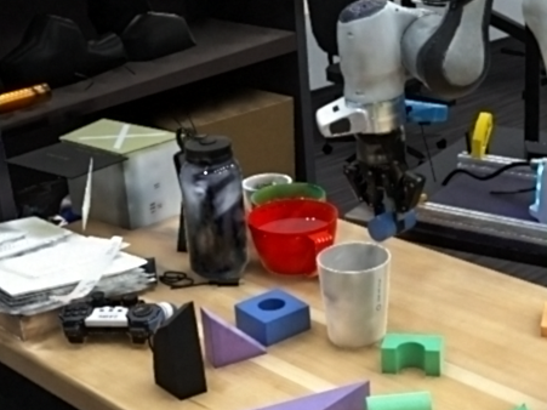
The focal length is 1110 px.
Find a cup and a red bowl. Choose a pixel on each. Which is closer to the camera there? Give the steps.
Cup: pixel (347, 292), depth ≈ 143.5 cm
Red bowl: pixel (295, 246), depth ≈ 166.0 cm
Compare the depths: 143.5 < 166.0
Closer to the camera: cup
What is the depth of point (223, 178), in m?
1.64
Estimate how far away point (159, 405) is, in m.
1.36
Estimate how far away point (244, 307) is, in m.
1.52
